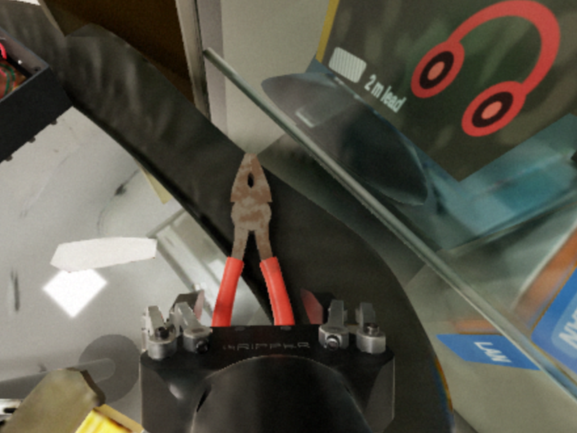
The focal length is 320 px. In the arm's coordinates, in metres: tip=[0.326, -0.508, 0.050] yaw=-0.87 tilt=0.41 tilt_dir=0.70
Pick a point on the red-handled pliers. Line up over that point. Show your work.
Red-handled pliers: pixel (256, 218)
Spot straight below the gripper: (251, 291)
Gap right in the image ≈ 0.005 m
Gap up in the image ≈ 0.054 m
Image right, in the arm's axes = (cos(yaw), sin(yaw)) = (cos(-0.87), sin(-0.87)) = (0.645, -0.764)
Image up, in the arm's axes = (-sin(yaw), cos(yaw)) = (0.764, 0.645)
Move = gap right × image right + gap up × image up = 0.005 × (0.645, -0.764) + 0.054 × (0.764, 0.645) = (0.044, 0.031) m
New position = tip + move = (0.326, -0.508) + (0.044, 0.031) = (0.370, -0.477) m
Length of the move = √(0.044² + 0.031²) = 0.054 m
Lined up already (within 0.02 m)? 0.054 ≥ 0.02, so no
